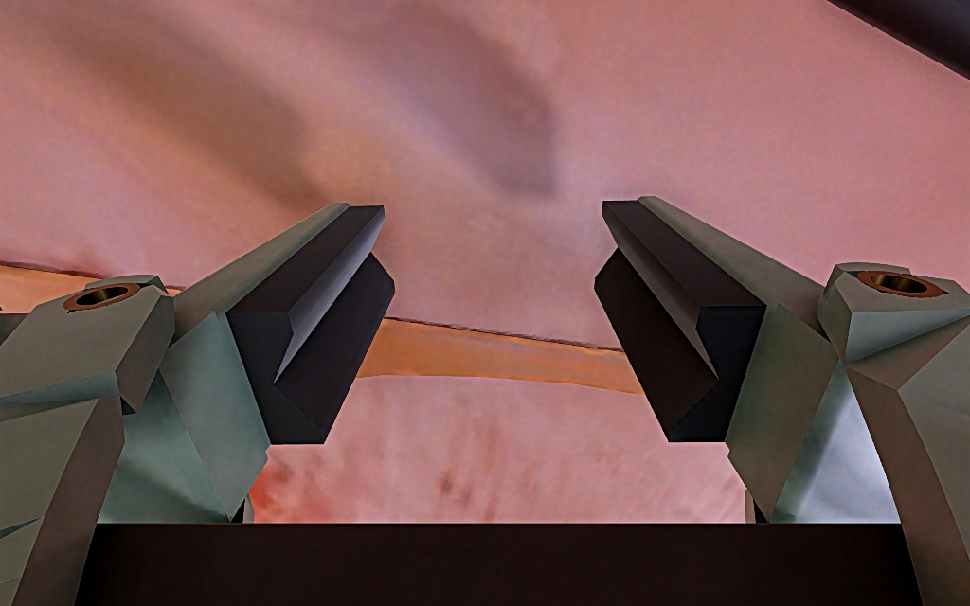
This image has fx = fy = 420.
The gripper must shift which way to line up with the spot at pixel column 531, row 363, left or right?
right
The gripper must shift which way to line up with the spot at pixel column 593, row 349, left or right?
right
Which horizontal and vertical shift centers the end effector on the spot at pixel column 499, row 362? Report lengths in mm. Number only. Positive means right and up.
(2, -43)
How far does the hand need to go straight ahead to be even with the spot at pixel column 593, row 349? Report lengths in mm. Number only.
13
